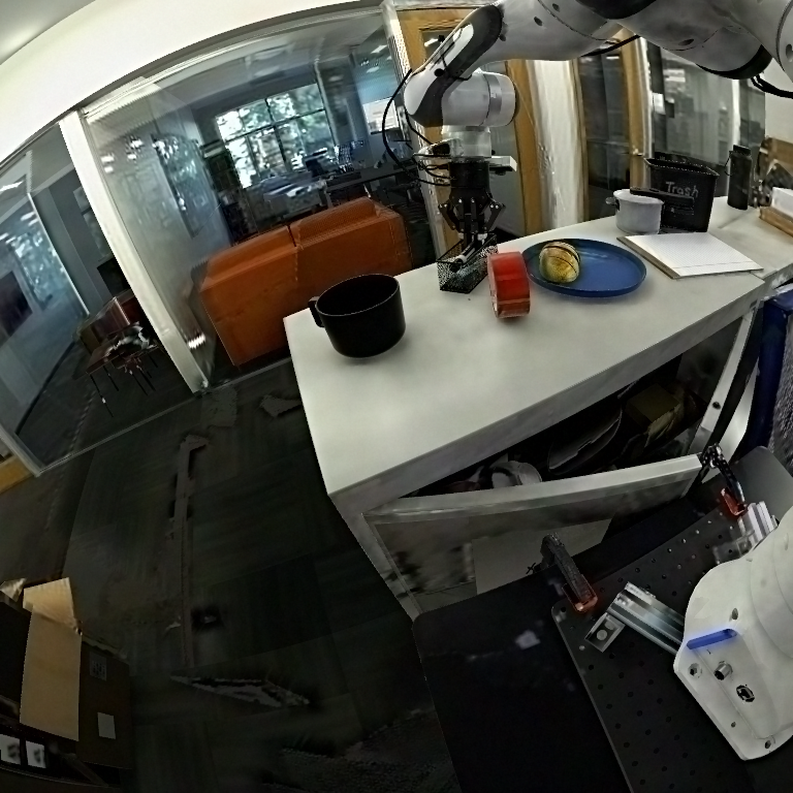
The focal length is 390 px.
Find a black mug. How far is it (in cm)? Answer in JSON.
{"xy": [370, 323], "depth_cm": 51.6}
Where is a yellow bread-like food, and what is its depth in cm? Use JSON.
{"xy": [561, 268], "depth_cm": 61.1}
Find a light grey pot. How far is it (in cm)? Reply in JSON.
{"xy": [651, 217], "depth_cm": 69.4}
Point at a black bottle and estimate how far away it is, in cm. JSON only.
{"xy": [740, 195], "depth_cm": 80.5}
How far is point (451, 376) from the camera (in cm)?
50.2
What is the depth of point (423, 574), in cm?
57.0
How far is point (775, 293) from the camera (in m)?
0.58
